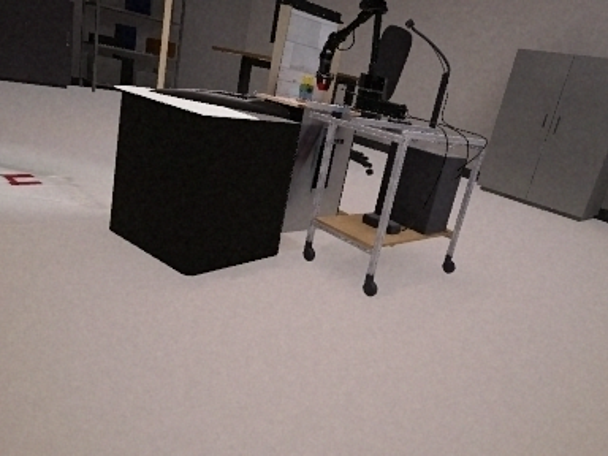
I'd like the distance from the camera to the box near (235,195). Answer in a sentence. From where the picture was taken, the box near (235,195) is about 1.47 m away.
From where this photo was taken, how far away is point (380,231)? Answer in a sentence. From the lens, point (380,231) is about 1.48 m away.
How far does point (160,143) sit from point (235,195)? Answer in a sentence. The distance of point (235,195) from point (160,143) is about 0.27 m.
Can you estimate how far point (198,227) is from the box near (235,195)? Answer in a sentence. The segment joining the box near (235,195) and point (198,227) has a length of 0.15 m.
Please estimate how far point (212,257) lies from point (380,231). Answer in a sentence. Taking depth into account, point (212,257) and point (380,231) are 0.54 m apart.
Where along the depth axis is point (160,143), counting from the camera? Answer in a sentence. Seen from the camera, point (160,143) lies at a depth of 1.43 m.
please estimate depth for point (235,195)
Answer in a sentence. The camera is separated from point (235,195) by 1.47 m.
